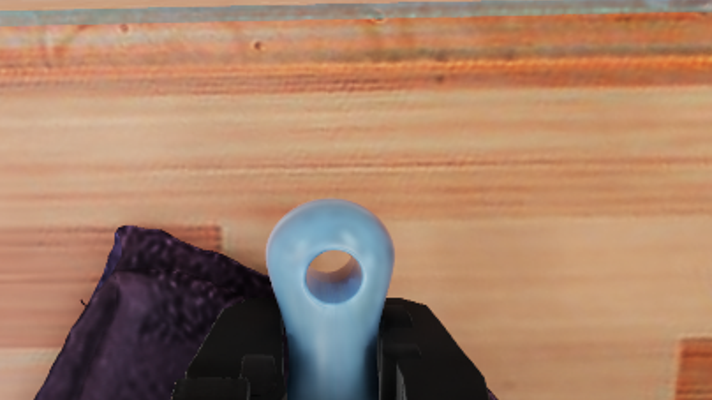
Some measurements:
1. Estimate how far from the lens the scoop spoon near [333, 302] is. Reply in plain English.
I'd say 179mm.
2. Estimate how far from the lens pixel [140, 50] is. Reply in plain English.
I'd say 214mm.
3. Estimate how far from the lens pixel [374, 274] is. Reply in plain English.
I'd say 177mm.
4. Estimate how far from the lens pixel [489, 332] is. Reply in plain English.
I'd say 240mm.
5. Estimate how far from the lens pixel [383, 150] is. Reply in plain English.
I'd say 224mm.
6. Estimate how far from the lens pixel [612, 80] is. Reply in plain English.
I'd say 221mm.
7. What's the camera depth reading for pixel [136, 252]? Reply in plain English.
I'd say 223mm.
8. I'm wondering how far pixel [136, 252] is from the scoop spoon near [333, 302]. Reply in plain English.
64mm or so.
